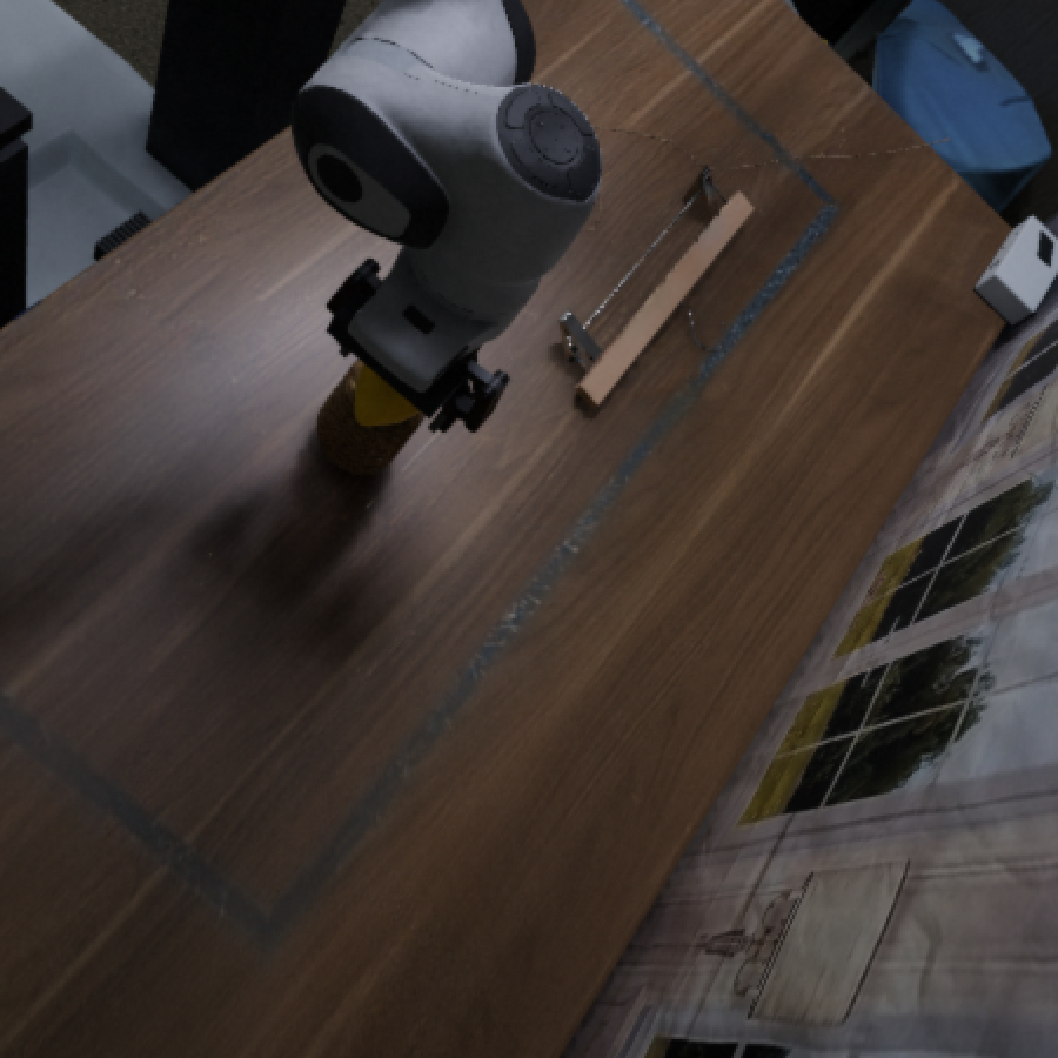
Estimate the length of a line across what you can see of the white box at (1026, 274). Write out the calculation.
True span ≈ 8.5 cm
Opposite edges: (994, 253), (1050, 290)
Span in the image = √((1050 − 994)² + (290 − 253)²) = 67 px
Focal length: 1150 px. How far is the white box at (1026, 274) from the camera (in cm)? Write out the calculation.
Distance from the camera = focal length × true span ÷ span in the image = 1150 × 8.5 ÷ 67 = 145.9 cm
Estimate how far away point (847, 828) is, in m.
0.84
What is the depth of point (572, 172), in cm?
64.6
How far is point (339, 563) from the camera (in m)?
0.99
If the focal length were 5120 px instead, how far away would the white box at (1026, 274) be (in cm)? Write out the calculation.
Distance from the camera = focal length × true span ÷ span in the image = 5120 × 8.5 ÷ 67 = 649.6 cm
